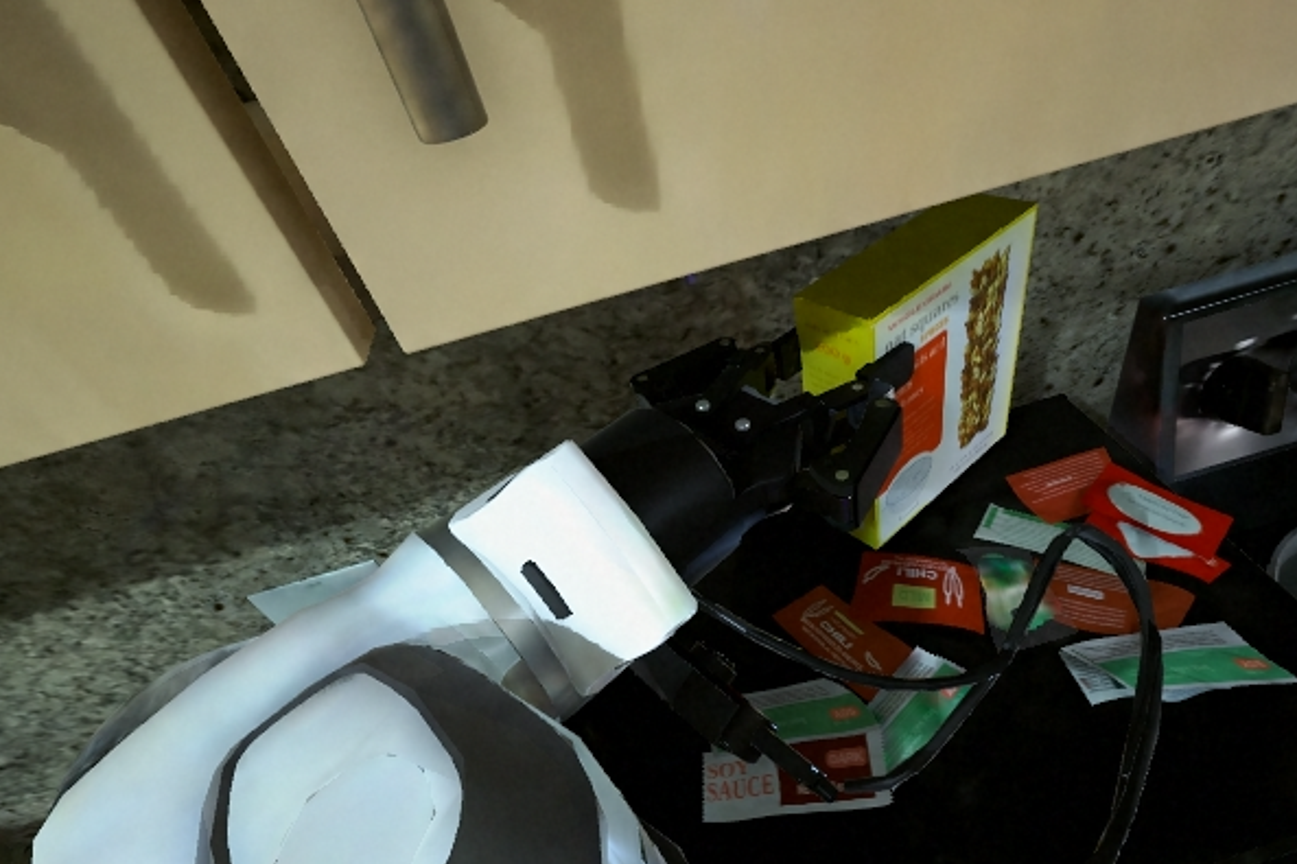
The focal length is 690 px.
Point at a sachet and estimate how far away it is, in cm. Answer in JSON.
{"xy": [1195, 519], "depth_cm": 42.4}
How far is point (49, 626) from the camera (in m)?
0.576
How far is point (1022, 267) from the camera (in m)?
0.370
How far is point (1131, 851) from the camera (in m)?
0.309
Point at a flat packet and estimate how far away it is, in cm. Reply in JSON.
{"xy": [1217, 666], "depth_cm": 35.1}
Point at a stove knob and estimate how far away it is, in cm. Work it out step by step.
Location: (1239, 388)
Endpoints: (1236, 426), (1255, 356)
Apparent size = sqrt((1255 - 1236)^2 + (426 - 356)^2) = 73 px
Actual size: about 5.2 cm
Distance from the camera = focal length * actual size / apparent size = 690 * 5.2 / 73 = 49.2 cm
